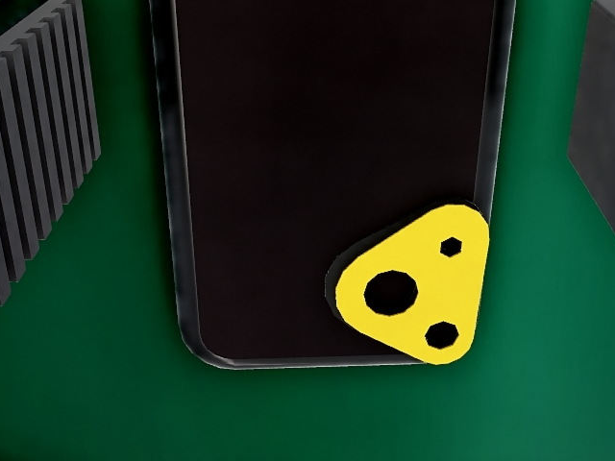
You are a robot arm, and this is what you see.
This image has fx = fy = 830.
the surface at (x=597, y=418) distance from the surface at (x=56, y=432) (metres) = 0.10
range to the surface at (x=168, y=330) (metres) = 0.14
the surface at (x=458, y=395) to the surface at (x=168, y=330) dist (metres) = 0.05
camera range to the surface at (x=498, y=78) (metres) = 0.11
distance the surface at (x=70, y=159) to the surface at (x=498, y=78) (metres) = 0.06
depth of the surface at (x=56, y=432) (metres) = 0.15
the surface at (x=107, y=52) depth (metres) = 0.12
the surface at (x=597, y=418) camera depth (metres) = 0.15
